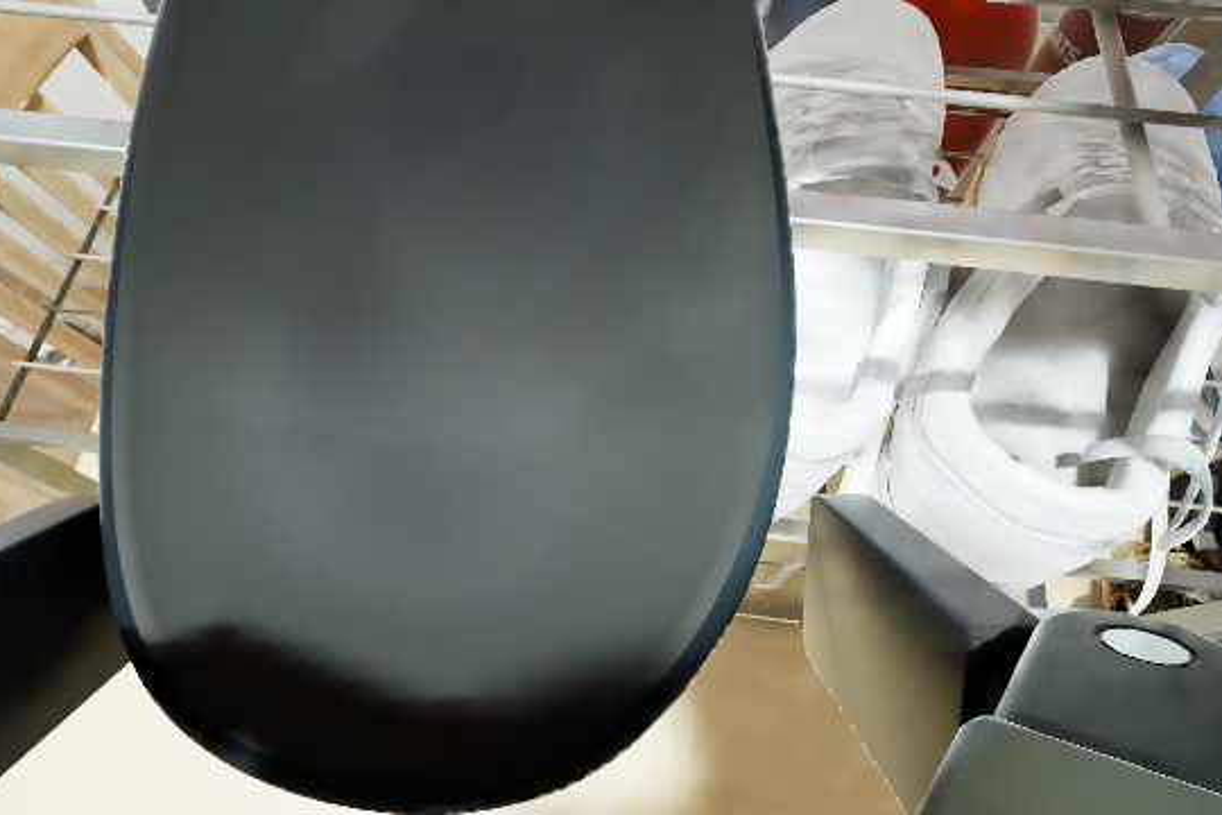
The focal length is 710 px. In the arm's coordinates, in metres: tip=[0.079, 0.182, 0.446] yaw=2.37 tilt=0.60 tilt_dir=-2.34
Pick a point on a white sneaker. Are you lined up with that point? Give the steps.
White sneaker: pixel (1137, 444)
Spot straight below the gripper: (554, 685)
Error right in the image ≈ 0.195 m
Error up in the image ≈ 0.056 m
Image right, in the arm's axes = (cos(yaw), sin(yaw)) = (cos(2.37), sin(2.37)) = (-0.717, 0.697)
Image up, in the arm's axes = (-sin(yaw), cos(yaw)) = (-0.697, -0.717)
Move = error right · image right + error up · image up = 0.195 · (-0.717, 0.697) + 0.056 · (-0.697, -0.717) = (-0.179, 0.096) m
Target = tip + move = (0.079, 0.182) + (-0.179, 0.096) = (-0.100, 0.278) m
Length of the move = √((-0.179)² + 0.096²) = 0.203 m
Lined up (within 0.02 m)? 0.203 ≥ 0.02, so no
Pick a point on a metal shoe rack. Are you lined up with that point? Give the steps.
Metal shoe rack: pixel (895, 229)
Spot straight below the gripper: (554, 685)
Error right in the image ≈ 0.069 m
Error up in the image ≈ 0.052 m
Image right, in the arm's axes = (cos(yaw), sin(yaw)) = (cos(2.37), sin(2.37)) = (-0.717, 0.697)
Image up, in the arm's axes = (-sin(yaw), cos(yaw)) = (-0.697, -0.717)
Move = error right · image right + error up · image up = 0.069 · (-0.717, 0.697) + 0.052 · (-0.697, -0.717) = (-0.086, 0.011) m
Target = tip + move = (0.079, 0.182) + (-0.086, 0.011) = (-0.007, 0.193) m
Length of the move = √((-0.086)² + 0.011²) = 0.087 m
Lined up (within 0.02 m)? 0.087 ≥ 0.02, so no
